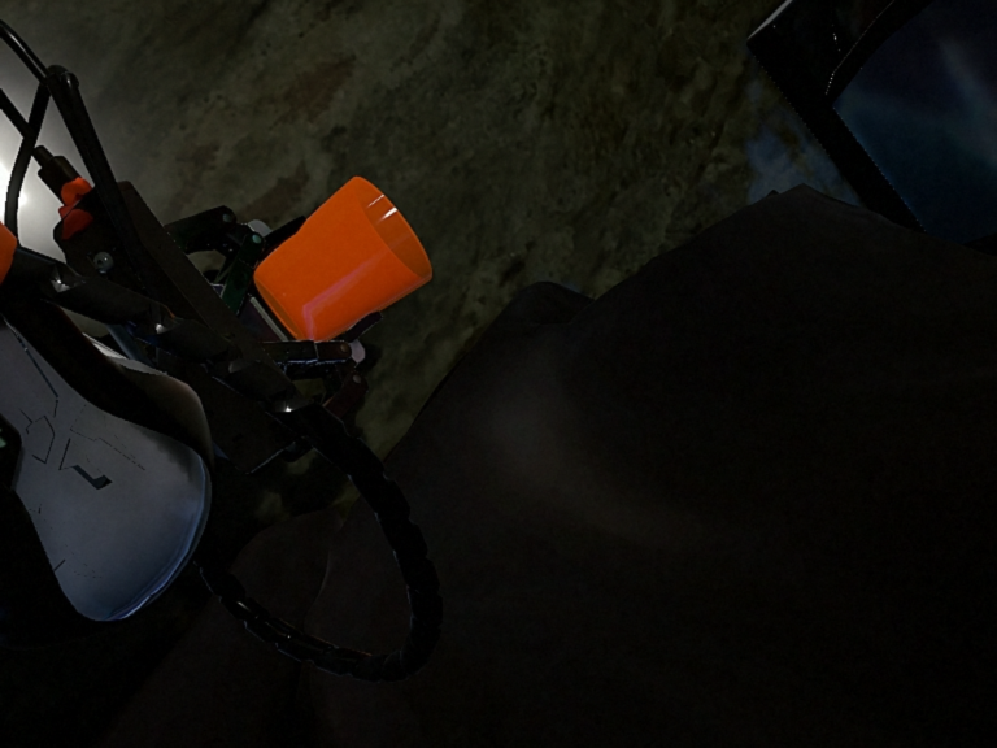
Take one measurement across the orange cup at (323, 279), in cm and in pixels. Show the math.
Real span: about 9.6 cm
Opposite edges: (276, 315), (404, 218)
Span in the image = sqrt((404 - 276)^2 + (315 - 218)^2) = 161 px
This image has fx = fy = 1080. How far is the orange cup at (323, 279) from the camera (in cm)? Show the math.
Depth = focal length * real span / span in the image = 1080 * 9.6 / 161 = 64.4 cm
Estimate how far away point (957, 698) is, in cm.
38.3
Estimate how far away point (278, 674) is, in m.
0.620
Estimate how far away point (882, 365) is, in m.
0.592
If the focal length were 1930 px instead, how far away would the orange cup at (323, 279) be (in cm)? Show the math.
Depth = focal length * real span / span in the image = 1930 * 9.6 / 161 = 115.1 cm
